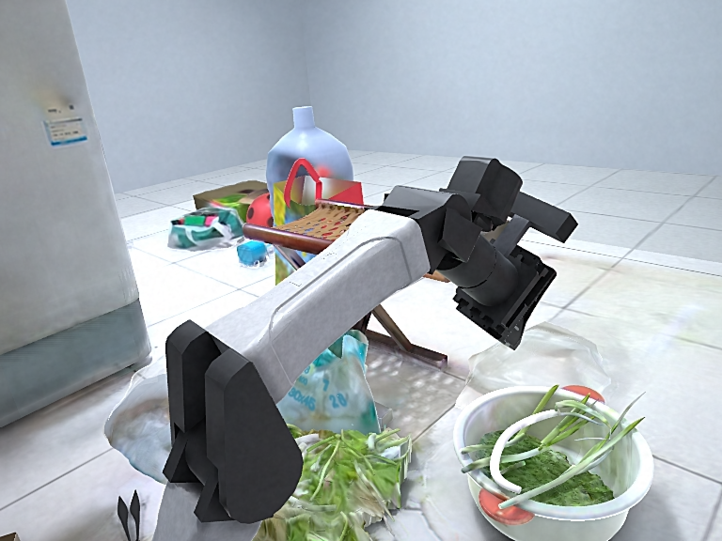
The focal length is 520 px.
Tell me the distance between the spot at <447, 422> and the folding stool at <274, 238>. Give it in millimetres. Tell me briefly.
Roughly 452 mm.
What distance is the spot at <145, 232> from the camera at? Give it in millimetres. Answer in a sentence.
The depth is 2174 mm.
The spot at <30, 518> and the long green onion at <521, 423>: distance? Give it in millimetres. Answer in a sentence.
They're about 746 mm apart.
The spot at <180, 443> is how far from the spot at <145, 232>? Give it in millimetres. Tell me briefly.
Roughly 1971 mm in a straight line.
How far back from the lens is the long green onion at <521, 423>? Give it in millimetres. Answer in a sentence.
The depth is 741 mm.
